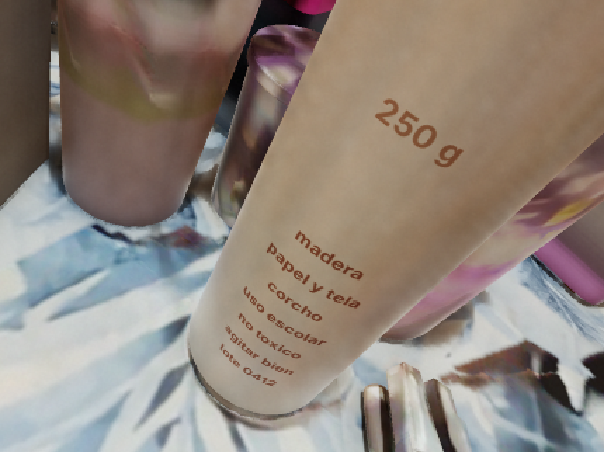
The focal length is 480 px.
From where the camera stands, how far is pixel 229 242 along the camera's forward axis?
0.145m

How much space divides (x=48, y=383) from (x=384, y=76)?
0.141 m

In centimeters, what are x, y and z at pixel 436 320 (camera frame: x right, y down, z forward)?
(5.7, 4.2, 21.5)

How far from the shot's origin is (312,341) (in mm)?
134

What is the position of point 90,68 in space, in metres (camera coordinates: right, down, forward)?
(-0.068, -0.051, 0.152)

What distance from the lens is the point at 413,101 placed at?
0.285ft

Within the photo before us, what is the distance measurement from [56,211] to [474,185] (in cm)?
17.1

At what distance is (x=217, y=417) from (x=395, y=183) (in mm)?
115

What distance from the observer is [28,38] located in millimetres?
161

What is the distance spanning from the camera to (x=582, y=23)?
74mm

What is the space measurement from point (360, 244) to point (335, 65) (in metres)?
0.037

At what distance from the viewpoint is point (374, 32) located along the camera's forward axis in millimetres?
88

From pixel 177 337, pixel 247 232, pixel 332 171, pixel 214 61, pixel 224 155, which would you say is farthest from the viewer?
pixel 224 155

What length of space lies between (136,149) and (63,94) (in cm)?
3.3

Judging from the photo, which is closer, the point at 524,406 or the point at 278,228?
the point at 278,228

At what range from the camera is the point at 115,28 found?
0.140 metres

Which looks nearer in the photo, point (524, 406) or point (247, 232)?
point (247, 232)

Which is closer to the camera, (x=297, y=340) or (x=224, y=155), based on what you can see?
(x=297, y=340)

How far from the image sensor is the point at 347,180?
0.330 feet

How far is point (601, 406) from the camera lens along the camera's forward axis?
254mm

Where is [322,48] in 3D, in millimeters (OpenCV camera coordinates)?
(4, -36, 103)

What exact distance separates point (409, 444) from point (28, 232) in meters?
0.165

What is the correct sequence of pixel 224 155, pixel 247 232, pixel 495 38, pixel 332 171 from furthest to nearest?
1. pixel 224 155
2. pixel 247 232
3. pixel 332 171
4. pixel 495 38
